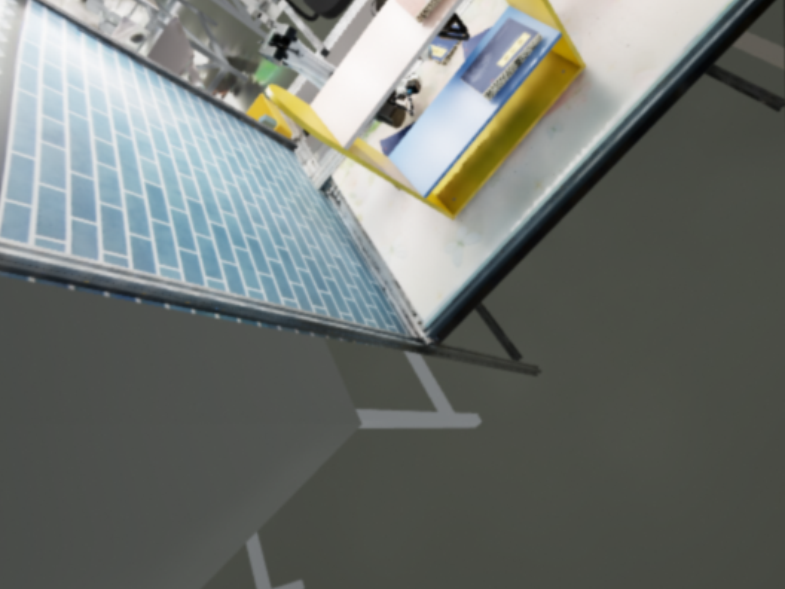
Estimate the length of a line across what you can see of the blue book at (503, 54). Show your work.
Real span ~ 18.7 cm
Edge pixels: (475, 90), (526, 26)
Span in pixels = sqrt((526 - 475)**2 + (90 - 26)**2) = 82 px
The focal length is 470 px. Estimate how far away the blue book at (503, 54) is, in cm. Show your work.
Distance from the camera = focal length * real span / span in pixels = 470 * 18.7 / 82 = 107.2 cm
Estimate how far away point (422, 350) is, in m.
1.256
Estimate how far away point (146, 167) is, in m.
0.977
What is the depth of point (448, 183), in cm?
130.4
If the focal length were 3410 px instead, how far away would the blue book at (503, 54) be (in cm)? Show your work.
Distance from the camera = focal length * real span / span in pixels = 3410 * 18.7 / 82 = 777.6 cm
